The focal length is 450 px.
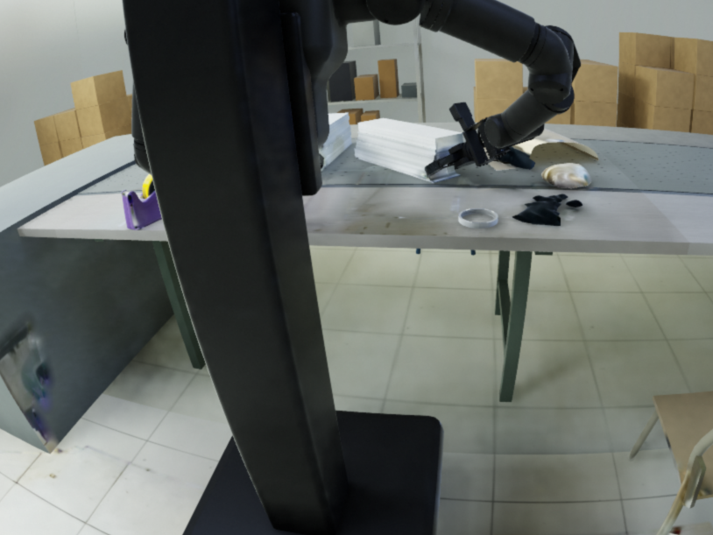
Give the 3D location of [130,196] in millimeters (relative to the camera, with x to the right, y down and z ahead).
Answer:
(-589, -178, 1061)

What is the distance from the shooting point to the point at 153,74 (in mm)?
446

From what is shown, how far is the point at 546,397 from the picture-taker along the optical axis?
149.9cm

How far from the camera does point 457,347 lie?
1.82 m

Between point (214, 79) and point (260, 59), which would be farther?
point (260, 59)

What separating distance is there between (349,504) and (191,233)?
2.419 ft

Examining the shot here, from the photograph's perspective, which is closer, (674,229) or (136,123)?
(136,123)

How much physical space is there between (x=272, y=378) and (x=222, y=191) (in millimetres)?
285

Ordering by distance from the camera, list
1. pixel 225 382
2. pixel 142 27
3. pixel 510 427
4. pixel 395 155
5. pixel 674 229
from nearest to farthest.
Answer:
pixel 142 27 → pixel 225 382 → pixel 674 229 → pixel 395 155 → pixel 510 427

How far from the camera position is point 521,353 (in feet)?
5.70

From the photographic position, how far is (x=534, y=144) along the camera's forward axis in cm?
126.7

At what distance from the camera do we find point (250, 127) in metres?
0.47

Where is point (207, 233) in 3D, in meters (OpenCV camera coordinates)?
(-0.184, -0.041, 0.535)

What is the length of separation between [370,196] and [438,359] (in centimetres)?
88.0

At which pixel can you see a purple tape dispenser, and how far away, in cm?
(149,211), 111.4 cm

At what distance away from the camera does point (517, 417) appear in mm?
1443

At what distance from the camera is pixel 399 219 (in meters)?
1.00

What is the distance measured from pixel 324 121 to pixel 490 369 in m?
1.30
